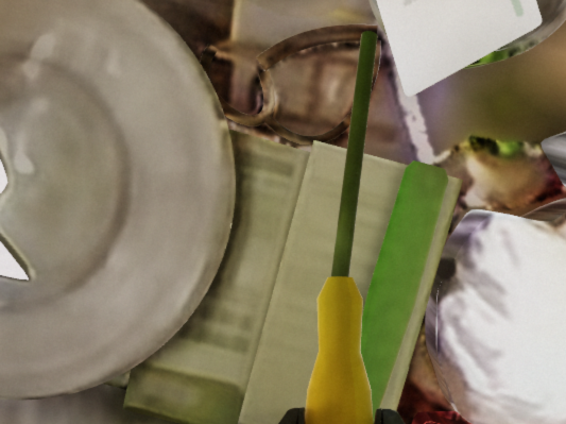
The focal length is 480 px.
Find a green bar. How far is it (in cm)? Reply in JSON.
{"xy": [397, 284], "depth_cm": 16.2}
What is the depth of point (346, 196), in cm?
9.7
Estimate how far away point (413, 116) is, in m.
0.191
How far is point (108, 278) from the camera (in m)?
0.159
